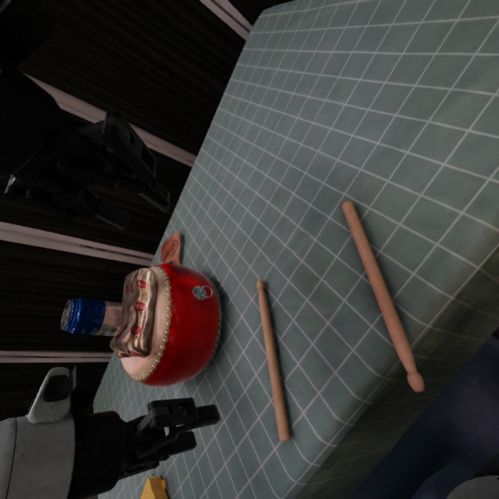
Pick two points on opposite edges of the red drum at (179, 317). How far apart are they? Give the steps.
Real size: about 21.9 cm
Opposite edges: (158, 386), (194, 269)
Size in the image = sqrt((194 - 158)^2 + (386 - 269)^2) = 122 px
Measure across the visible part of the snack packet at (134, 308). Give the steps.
Real size: about 14.9 cm
Opposite edges: (129, 357), (139, 269)
Size in the image = sqrt((139 - 129)^2 + (357 - 269)^2) = 89 px
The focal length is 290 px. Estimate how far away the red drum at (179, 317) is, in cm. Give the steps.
Depth = focal length * real size / size in the image = 290 * 21.9 / 122 = 52.1 cm
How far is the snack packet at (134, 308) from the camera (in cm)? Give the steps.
Depth = focal length * real size / size in the image = 290 * 14.9 / 89 = 48.6 cm
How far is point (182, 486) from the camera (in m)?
0.56
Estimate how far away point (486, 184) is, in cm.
28.8
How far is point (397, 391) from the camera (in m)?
0.36
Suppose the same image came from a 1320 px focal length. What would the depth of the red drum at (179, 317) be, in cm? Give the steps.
Depth = focal length * real size / size in the image = 1320 * 21.9 / 122 = 237.0 cm
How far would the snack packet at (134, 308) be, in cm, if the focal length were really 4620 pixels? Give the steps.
Depth = focal length * real size / size in the image = 4620 * 14.9 / 89 = 773.5 cm
